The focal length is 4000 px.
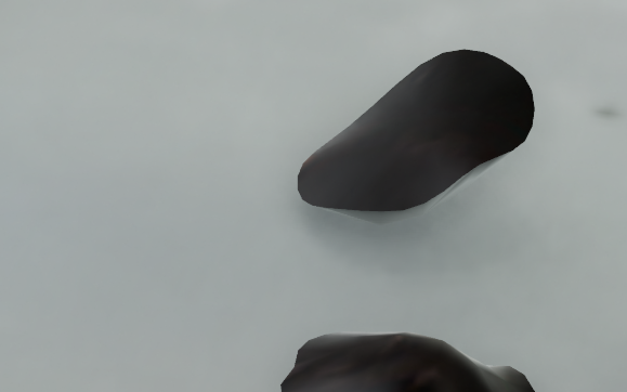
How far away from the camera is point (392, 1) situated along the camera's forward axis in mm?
843

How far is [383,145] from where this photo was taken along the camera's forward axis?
0.763 metres

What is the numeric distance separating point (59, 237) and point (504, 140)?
0.086 metres

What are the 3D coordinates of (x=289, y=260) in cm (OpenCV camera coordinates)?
(-0.4, 1.2, 74.9)

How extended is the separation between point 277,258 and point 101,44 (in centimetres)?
9.1

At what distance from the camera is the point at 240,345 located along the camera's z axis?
2.369 ft

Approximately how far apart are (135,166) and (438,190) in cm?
6.5

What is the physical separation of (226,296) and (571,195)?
0.078 metres

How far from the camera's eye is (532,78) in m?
0.815

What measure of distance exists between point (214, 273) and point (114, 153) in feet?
0.160

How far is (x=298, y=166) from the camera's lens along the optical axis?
2.559ft

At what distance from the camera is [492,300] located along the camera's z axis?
0.739m

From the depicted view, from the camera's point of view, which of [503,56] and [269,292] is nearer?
[269,292]

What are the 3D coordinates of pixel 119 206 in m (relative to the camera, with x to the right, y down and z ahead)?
(-0.037, 0.002, 0.764)

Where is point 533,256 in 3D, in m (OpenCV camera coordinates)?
(0.041, 0.011, 0.753)

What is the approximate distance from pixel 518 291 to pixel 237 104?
0.087 m

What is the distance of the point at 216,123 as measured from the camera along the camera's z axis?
31.24 inches

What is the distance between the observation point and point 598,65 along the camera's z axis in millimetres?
821

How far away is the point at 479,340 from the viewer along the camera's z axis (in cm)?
72.7
